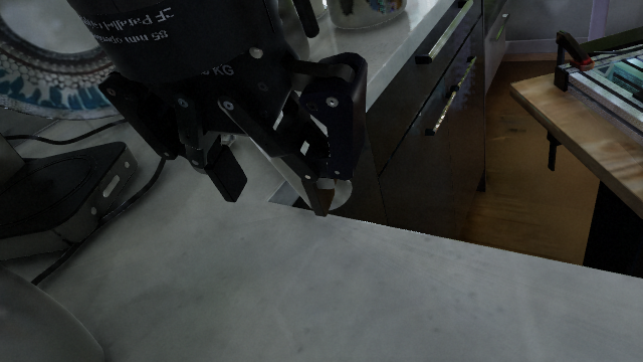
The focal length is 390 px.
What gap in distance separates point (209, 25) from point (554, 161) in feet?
3.182

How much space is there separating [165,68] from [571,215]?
1.611m

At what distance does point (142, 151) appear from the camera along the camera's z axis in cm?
59.5

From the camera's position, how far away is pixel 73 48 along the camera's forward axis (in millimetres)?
719

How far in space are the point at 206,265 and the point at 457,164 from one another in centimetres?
97.0

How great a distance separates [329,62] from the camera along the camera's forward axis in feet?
0.570

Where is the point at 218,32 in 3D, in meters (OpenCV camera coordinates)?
(-0.037, -0.053, 0.141)

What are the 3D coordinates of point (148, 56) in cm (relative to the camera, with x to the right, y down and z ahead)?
(-6.2, -4.4, 14.1)

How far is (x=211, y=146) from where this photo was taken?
0.794 ft

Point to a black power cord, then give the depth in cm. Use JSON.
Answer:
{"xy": [151, 182], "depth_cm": 49.5}

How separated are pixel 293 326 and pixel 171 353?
9.7 cm

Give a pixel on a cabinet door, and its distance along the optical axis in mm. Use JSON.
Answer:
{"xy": [470, 99], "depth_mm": 1211}

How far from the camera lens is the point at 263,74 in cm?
16.6

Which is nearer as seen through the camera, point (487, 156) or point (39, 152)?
point (39, 152)

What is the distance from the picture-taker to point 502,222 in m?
1.481

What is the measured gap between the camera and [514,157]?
1.748 metres

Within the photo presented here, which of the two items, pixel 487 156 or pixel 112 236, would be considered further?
pixel 487 156

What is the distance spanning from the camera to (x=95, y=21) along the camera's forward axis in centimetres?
13.6

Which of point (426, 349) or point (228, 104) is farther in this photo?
point (426, 349)
